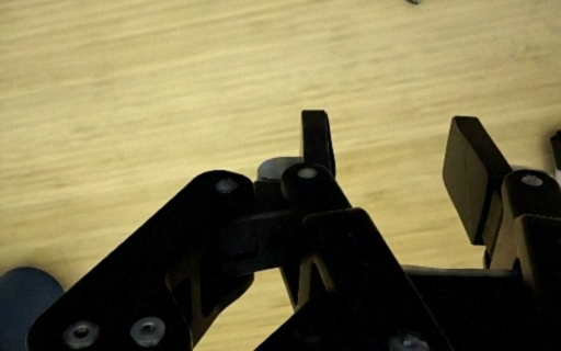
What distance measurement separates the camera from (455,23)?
0.392 metres

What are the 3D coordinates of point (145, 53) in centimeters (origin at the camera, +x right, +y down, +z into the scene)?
(-9.8, -8.8, 40.5)

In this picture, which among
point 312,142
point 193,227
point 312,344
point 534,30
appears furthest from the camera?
point 534,30

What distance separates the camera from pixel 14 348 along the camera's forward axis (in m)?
0.373

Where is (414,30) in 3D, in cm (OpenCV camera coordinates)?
(9.4, -10.2, 39.4)

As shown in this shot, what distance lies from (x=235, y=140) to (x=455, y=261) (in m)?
0.200

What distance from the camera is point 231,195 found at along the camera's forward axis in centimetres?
11.9

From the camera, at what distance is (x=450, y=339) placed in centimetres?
8.7

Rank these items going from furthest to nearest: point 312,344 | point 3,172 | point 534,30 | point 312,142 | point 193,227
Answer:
point 3,172
point 534,30
point 312,142
point 193,227
point 312,344

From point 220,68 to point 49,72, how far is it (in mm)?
126

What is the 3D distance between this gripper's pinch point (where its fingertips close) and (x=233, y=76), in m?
0.252

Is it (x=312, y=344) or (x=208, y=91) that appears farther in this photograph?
(x=208, y=91)

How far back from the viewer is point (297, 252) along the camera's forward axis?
0.131 metres

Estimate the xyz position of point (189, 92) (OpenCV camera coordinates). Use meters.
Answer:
(-0.067, -0.061, 0.413)

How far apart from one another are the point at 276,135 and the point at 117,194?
0.134m

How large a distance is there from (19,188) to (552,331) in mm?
436

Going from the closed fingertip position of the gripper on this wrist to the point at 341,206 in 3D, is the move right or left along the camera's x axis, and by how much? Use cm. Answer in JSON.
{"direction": "left", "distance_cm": 2.0}

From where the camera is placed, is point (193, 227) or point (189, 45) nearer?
point (193, 227)

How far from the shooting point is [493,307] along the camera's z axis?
0.094 metres

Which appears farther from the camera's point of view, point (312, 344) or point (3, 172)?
point (3, 172)

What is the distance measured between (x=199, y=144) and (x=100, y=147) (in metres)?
0.077

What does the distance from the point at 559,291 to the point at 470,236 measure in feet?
0.196

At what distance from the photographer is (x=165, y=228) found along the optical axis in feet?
0.352

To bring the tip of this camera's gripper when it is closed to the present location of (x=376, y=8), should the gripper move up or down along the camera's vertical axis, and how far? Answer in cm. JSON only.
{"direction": "up", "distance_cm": 10.6}

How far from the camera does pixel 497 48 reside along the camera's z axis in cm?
39.6

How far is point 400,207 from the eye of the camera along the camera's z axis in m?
0.435

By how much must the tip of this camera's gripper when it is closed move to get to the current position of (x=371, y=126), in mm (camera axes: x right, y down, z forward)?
(36, -25, 243)
